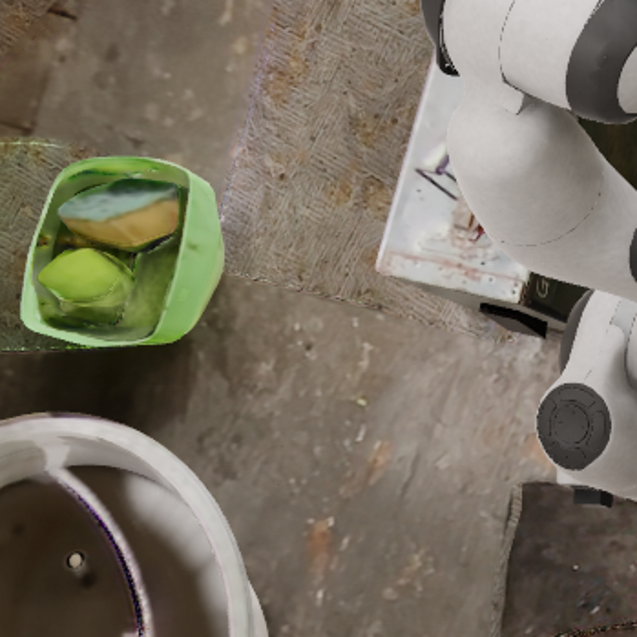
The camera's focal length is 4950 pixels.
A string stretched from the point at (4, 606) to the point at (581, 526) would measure 0.57 m.
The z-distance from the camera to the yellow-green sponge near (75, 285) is 4.75 m.
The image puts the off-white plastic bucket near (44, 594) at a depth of 4.66 m.
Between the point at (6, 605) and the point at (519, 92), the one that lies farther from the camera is the point at (6, 605).
